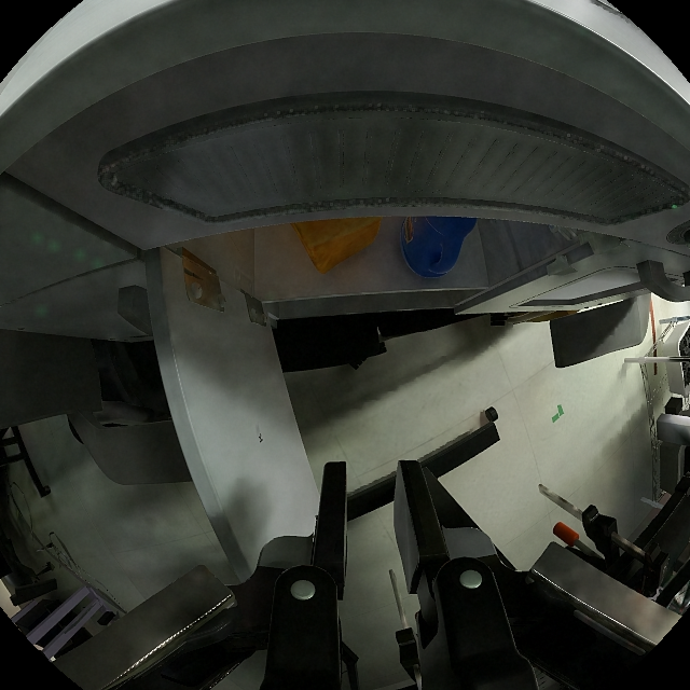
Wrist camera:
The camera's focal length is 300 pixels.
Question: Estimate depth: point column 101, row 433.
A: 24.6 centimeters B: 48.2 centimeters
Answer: A

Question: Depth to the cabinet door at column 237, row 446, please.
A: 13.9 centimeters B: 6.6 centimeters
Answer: A

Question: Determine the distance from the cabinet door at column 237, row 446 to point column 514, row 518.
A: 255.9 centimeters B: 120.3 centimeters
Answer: B

